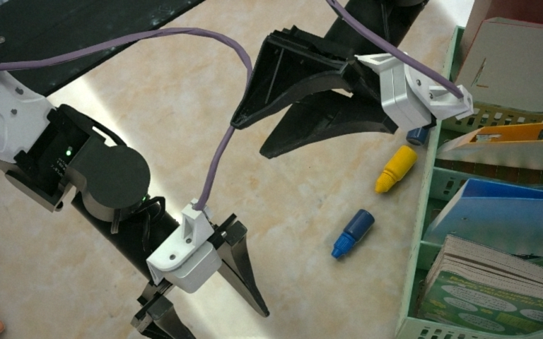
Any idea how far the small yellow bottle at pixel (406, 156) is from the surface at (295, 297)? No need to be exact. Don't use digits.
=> Nineteen centimetres.
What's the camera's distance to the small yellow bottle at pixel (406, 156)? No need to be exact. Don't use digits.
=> One hundred eighty-one centimetres.
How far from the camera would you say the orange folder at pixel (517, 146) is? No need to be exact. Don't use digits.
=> One hundred fifty-nine centimetres.
